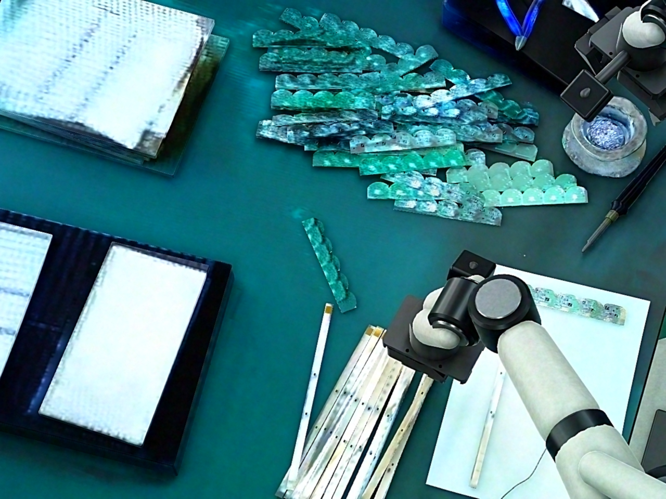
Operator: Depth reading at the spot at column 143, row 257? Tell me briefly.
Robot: 1.83 meters.
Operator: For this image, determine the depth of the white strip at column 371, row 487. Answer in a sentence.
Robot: Its depth is about 1.70 meters.
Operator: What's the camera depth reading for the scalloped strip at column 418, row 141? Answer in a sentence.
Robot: The depth is 1.92 meters.
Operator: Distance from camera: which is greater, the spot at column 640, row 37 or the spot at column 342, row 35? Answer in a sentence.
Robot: My answer is the spot at column 342, row 35.
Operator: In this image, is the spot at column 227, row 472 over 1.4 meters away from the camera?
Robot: Yes
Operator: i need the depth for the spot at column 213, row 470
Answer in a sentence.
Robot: The camera is 1.77 meters from the spot at column 213, row 470.
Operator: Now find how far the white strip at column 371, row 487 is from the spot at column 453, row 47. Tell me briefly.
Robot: Roughly 0.62 meters.
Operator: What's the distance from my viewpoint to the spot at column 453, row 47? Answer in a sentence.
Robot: Its depth is about 2.00 meters.
